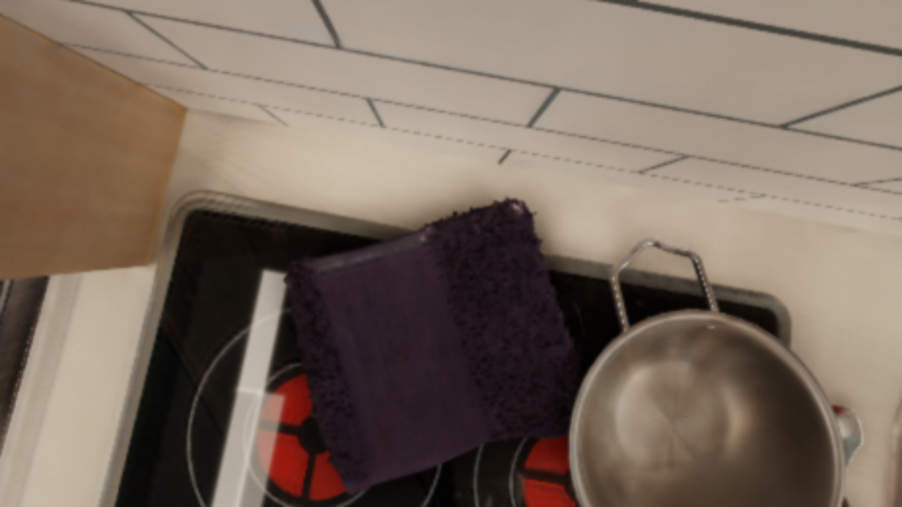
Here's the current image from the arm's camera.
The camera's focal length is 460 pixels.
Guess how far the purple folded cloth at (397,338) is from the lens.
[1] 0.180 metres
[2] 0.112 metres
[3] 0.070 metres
[1]
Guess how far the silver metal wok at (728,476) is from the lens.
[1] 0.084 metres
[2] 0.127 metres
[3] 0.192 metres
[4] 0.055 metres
[3]
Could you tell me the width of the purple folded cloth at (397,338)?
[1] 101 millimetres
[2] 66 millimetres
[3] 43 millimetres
[1]
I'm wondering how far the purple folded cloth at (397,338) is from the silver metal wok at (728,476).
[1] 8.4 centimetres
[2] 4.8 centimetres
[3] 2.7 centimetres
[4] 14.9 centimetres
[4]
